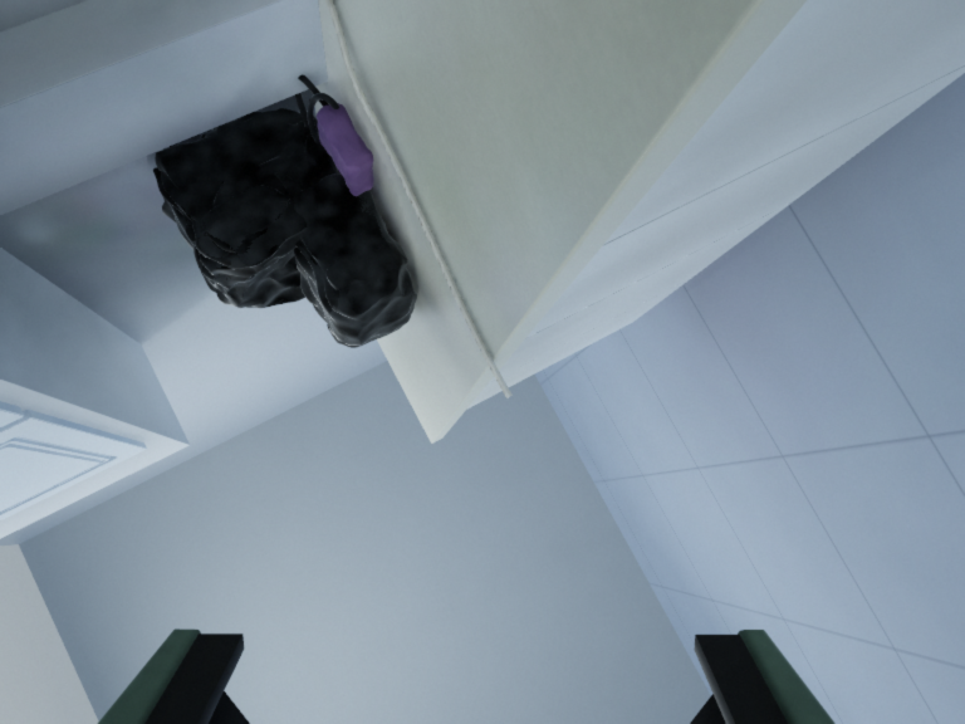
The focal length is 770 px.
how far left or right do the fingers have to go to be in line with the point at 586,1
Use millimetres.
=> 59 to the right
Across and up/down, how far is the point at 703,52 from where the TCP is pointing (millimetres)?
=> 104 to the right and 136 up
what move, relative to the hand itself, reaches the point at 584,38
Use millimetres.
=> 61 to the right, 156 up and 345 forward
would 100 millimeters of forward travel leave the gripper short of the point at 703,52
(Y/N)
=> Y
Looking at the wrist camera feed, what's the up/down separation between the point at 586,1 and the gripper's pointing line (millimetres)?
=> 172 up
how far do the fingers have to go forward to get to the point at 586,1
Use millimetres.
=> 330
